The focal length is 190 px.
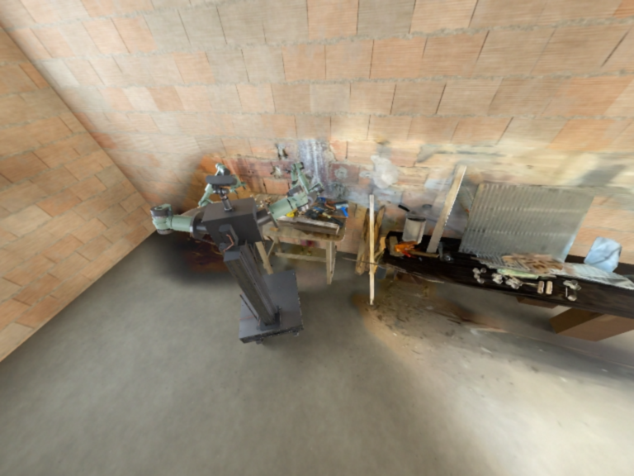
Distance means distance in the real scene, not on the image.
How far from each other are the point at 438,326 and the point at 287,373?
151.3cm

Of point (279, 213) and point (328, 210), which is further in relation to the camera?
point (328, 210)

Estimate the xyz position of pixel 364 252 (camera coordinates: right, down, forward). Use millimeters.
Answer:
(538, 164, 2202)

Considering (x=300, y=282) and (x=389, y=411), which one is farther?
(x=300, y=282)

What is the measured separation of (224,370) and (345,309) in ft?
4.17

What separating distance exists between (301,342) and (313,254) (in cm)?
109.2

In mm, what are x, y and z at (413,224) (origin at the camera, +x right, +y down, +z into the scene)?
(908, -129, 1832)

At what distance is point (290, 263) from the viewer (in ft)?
8.40

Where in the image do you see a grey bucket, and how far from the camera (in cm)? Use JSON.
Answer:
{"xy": [413, 231], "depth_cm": 185.2}

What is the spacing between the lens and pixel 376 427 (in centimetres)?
145.3

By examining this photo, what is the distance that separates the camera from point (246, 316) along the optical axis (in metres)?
1.72

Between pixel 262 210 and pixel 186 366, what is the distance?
1732 mm

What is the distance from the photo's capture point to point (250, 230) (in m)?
1.15

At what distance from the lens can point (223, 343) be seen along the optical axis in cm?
191.8

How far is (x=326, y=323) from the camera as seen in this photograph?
6.560 ft

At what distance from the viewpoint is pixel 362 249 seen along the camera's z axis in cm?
219.5

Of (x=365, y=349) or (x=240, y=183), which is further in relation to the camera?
(x=365, y=349)

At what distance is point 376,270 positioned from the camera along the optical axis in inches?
95.02
